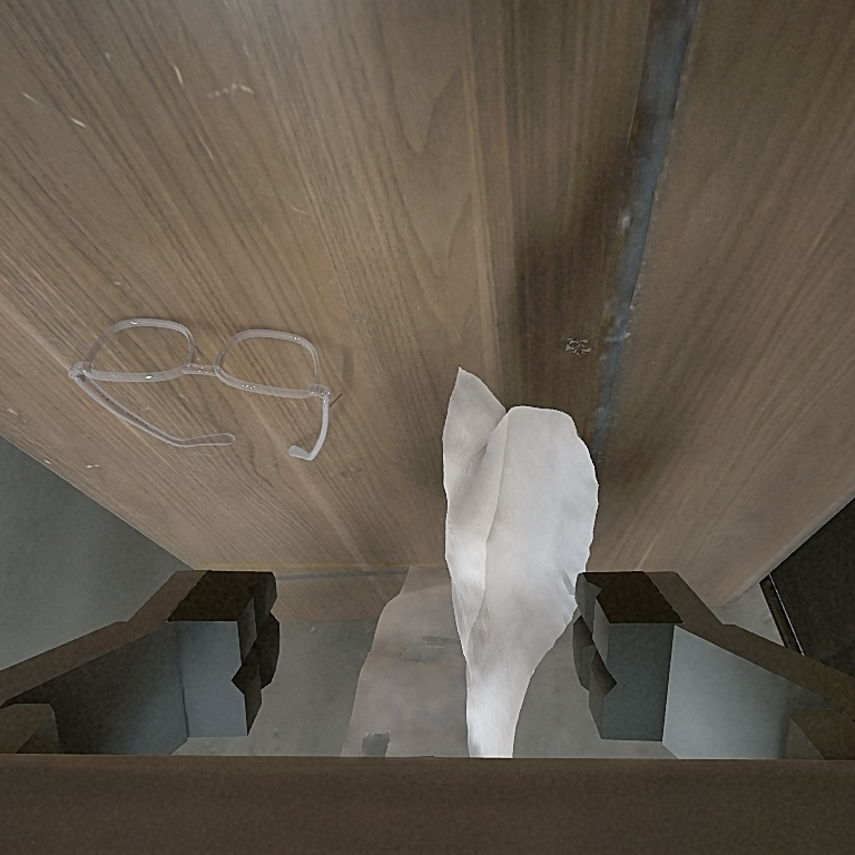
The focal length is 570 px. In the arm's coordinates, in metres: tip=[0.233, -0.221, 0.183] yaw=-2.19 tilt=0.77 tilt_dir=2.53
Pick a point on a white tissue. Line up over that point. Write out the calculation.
White tissue: pixel (539, 464)
Going straight down, the gripper lands at: (425, 20)
Offset right in the picture ≈ 0.026 m
Offset up in the picture ≈ -0.022 m
Picture right, in the arm's axes = (cos(yaw), sin(yaw)) = (cos(-2.19), sin(-2.19)) = (-0.580, -0.814)
Picture up, in the arm's axes = (-sin(yaw), cos(yaw)) = (0.814, -0.580)
Move = offset right × picture right + offset up × picture up = 0.026 × (-0.580, -0.814) + (-0.022) × (0.814, -0.580) = (-0.033, -0.008) m
New position = tip + move = (0.233, -0.221) + (-0.033, -0.008) = (0.200, -0.229) m
Length of the move = √((-0.033)² + (-0.008)²) = 0.034 m
Already lined up (within 0.02 m)? 0.034 ≥ 0.02, so no
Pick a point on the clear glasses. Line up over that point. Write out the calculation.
Clear glasses: pixel (156, 354)
Going straight down, the gripper lands at: (425, 20)
Offset right in the picture ≈ -0.157 m
Offset up in the picture ≈ -0.151 m
Picture right, in the arm's axes = (cos(yaw), sin(yaw)) = (cos(-2.19), sin(-2.19)) = (-0.580, -0.814)
Picture up, in the arm's axes = (-sin(yaw), cos(yaw)) = (0.814, -0.580)
Move = offset right × picture right + offset up × picture up = -0.157 × (-0.580, -0.814) + (-0.151) × (0.814, -0.580) = (-0.032, 0.215) m
New position = tip + move = (0.233, -0.221) + (-0.032, 0.215) = (0.201, -0.006) m
Length of the move = √((-0.032)² + 0.215²) = 0.217 m
Already lined up (within 0.02 m)? 0.217 ≥ 0.02, so no
